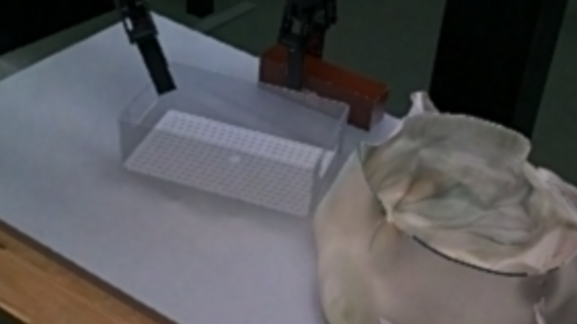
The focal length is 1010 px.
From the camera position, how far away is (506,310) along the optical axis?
1019 mm

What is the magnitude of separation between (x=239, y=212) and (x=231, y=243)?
2.29 inches

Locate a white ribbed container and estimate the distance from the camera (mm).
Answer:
(274, 152), 1309 mm

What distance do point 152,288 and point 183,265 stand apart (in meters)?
0.049

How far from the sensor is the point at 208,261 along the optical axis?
113.6cm

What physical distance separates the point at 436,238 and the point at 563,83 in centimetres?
178.8

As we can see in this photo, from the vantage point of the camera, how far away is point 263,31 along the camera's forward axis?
115.70 inches

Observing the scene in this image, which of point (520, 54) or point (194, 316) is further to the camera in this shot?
point (520, 54)

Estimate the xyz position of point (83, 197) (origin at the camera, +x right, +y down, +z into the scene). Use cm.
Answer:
(-24.5, 4.3, 121.3)

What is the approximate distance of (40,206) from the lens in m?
1.194

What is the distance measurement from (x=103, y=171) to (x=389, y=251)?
1.317 ft

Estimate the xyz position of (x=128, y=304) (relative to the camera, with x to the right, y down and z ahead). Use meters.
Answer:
(-0.173, 0.155, 1.093)

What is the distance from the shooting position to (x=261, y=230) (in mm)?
1187

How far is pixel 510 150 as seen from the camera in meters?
1.239

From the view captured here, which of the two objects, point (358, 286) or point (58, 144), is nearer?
point (358, 286)

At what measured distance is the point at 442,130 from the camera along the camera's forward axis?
1242 mm

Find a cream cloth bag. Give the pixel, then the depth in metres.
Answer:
[440, 183], 1.244 metres

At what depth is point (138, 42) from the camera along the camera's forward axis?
112.0 centimetres

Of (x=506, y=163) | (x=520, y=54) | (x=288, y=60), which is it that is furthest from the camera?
(x=520, y=54)
